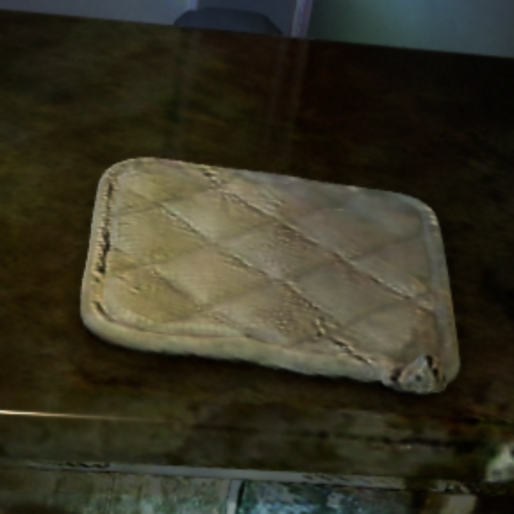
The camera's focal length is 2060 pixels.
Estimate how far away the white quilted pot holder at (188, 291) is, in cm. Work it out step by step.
Real size ≈ 19.7 cm
Edge pixels: (89, 244), (451, 300)
Size in pixels = √((451 − 89)² + (300 − 244)²) = 366 px
Depth = focal length × real size / size in pixels = 2060 × 19.7 / 366 = 110.9 cm
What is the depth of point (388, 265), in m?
1.13
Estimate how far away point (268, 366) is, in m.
1.04
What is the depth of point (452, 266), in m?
1.17
